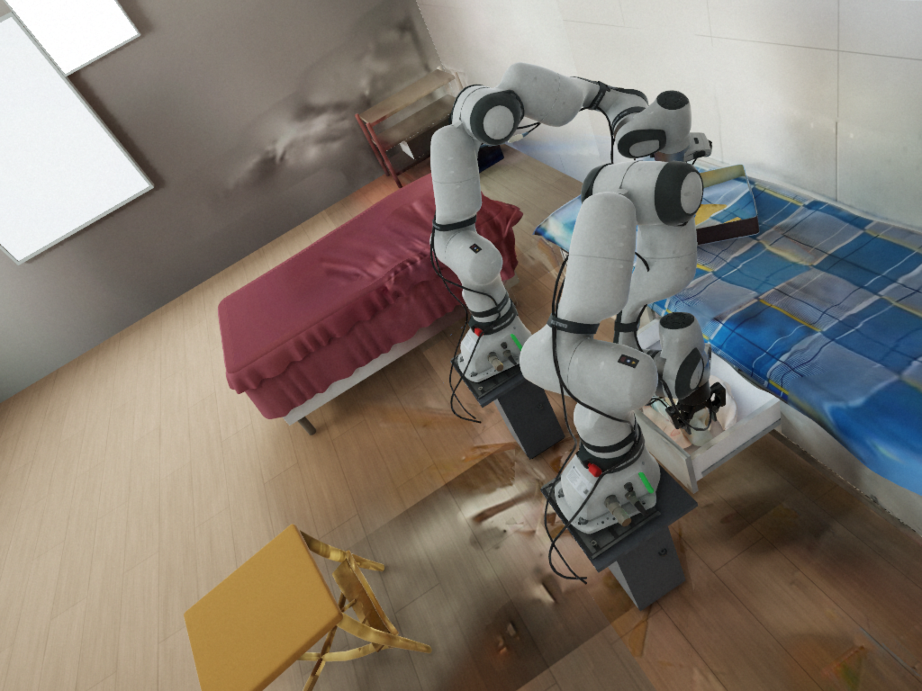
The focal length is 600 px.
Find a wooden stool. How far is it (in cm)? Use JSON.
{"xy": [284, 598], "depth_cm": 139.5}
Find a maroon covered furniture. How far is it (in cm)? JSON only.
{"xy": [361, 309], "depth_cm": 210.4}
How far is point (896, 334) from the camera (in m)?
1.22
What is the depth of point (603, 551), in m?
1.18
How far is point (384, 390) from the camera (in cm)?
239.8
